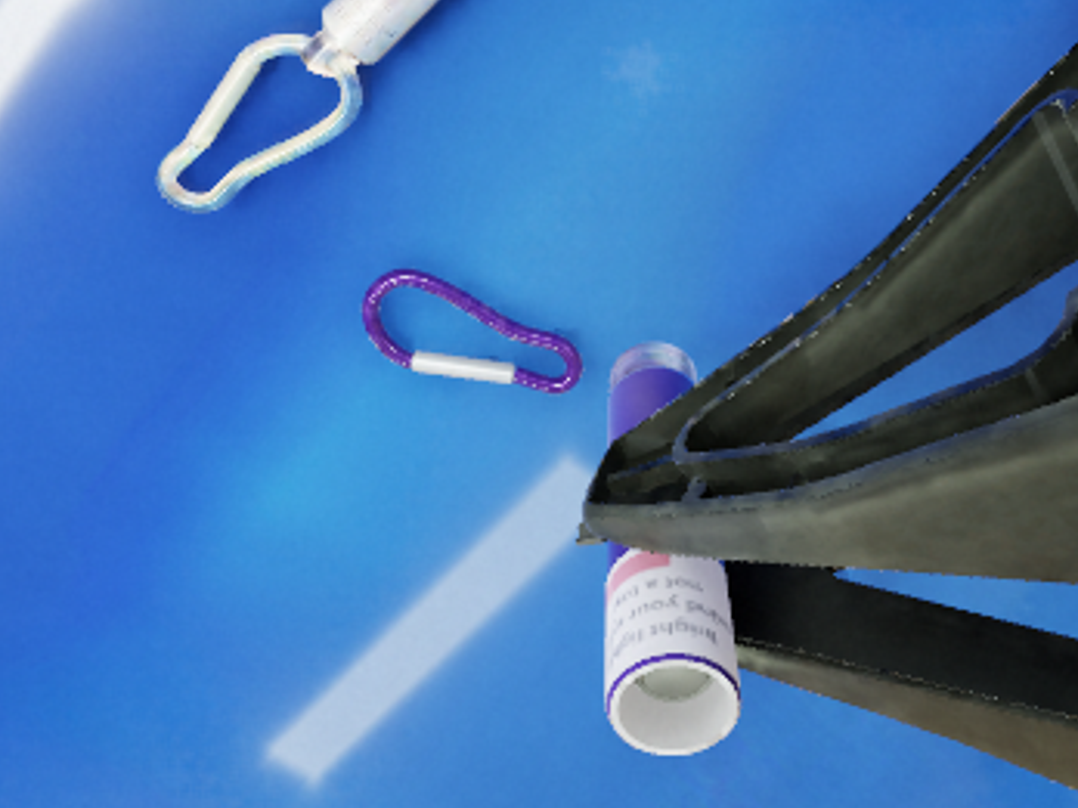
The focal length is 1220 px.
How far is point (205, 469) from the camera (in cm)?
26.9
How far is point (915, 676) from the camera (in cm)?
11.4
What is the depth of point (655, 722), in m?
0.12
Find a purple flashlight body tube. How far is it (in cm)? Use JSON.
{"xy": [652, 620], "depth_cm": 11.7}
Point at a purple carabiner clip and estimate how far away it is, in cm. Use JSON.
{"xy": [528, 376], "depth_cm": 25.7}
